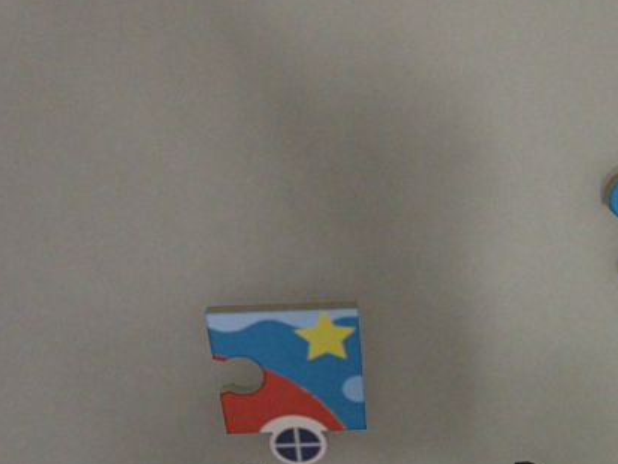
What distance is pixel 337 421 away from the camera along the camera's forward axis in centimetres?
12.6

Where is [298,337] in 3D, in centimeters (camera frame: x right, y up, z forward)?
(-0.2, -2.0, 11.8)

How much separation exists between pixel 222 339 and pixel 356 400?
29 millimetres

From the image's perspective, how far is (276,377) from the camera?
0.402 feet

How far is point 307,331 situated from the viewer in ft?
0.39

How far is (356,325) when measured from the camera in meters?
0.12

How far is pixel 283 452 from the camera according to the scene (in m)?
0.13

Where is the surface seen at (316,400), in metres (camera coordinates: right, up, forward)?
(0.002, -0.033, 0.124)

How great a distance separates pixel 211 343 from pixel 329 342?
0.073 ft

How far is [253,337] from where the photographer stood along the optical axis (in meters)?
0.12

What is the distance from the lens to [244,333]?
0.12m

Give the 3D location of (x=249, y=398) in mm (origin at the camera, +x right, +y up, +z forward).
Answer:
(-12, -33, 125)

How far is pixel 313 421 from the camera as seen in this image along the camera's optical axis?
126mm

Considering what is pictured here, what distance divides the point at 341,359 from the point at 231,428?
0.03 metres

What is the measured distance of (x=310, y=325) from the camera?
0.385 feet
